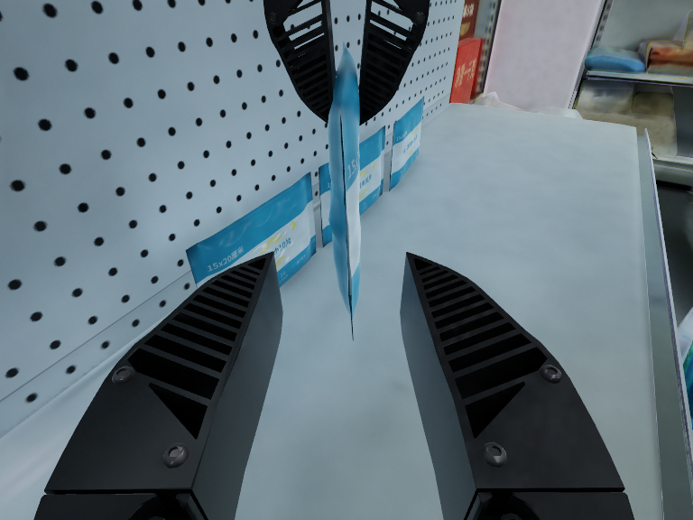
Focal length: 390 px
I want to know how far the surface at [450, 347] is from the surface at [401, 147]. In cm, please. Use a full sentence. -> From the surface at [450, 347] to the surface at [401, 147] it is 41.7 centimeters.
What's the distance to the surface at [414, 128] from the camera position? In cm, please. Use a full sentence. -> The surface at [414, 128] has a depth from the camera of 50.2 centimeters.
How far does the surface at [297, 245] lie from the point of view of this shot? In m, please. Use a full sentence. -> The depth of the surface at [297, 245] is 0.333 meters.
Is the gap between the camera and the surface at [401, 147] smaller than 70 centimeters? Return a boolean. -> True
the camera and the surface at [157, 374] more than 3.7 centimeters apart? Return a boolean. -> True
